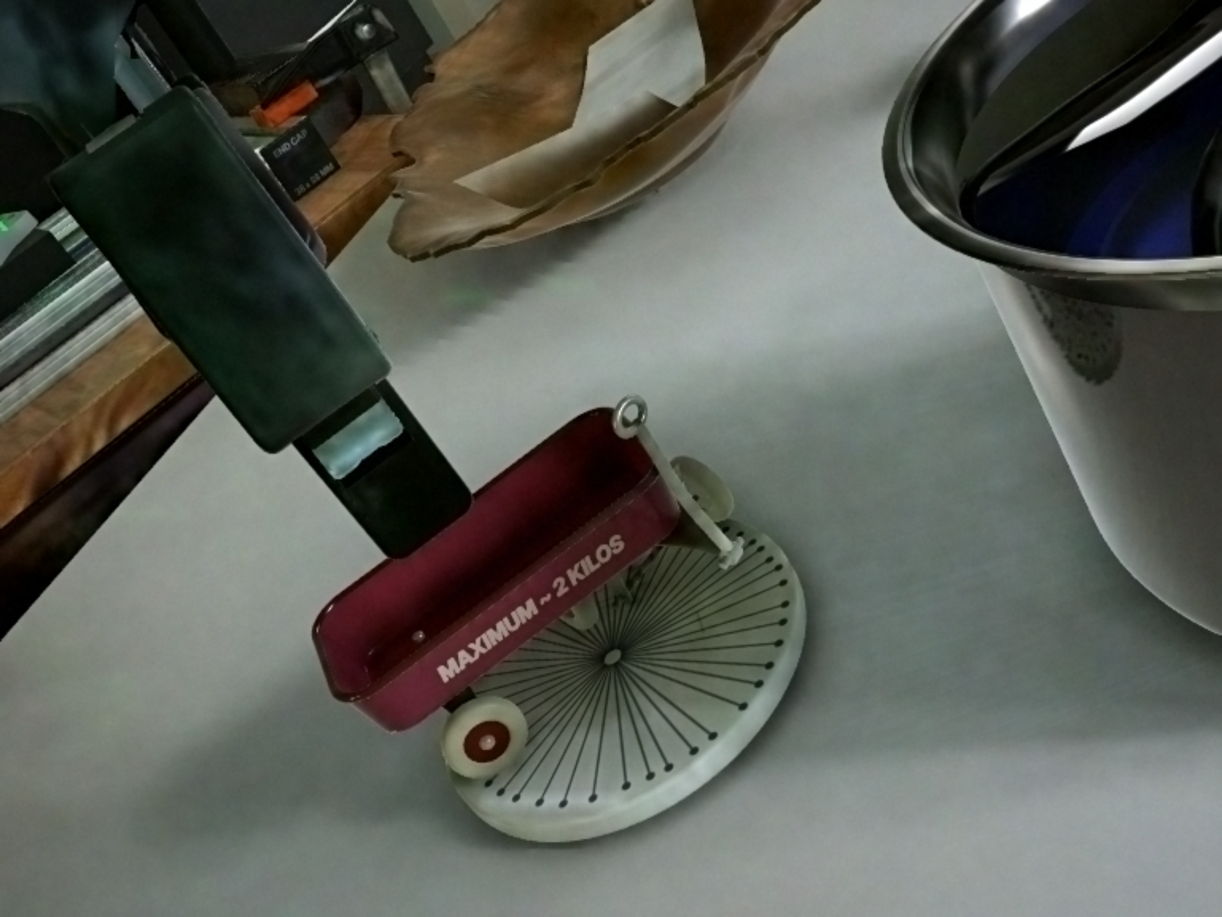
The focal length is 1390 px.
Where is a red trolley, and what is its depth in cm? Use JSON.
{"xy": [572, 479], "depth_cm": 37.4}
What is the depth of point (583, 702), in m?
0.351
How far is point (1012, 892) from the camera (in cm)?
26.1
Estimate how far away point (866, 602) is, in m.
0.341
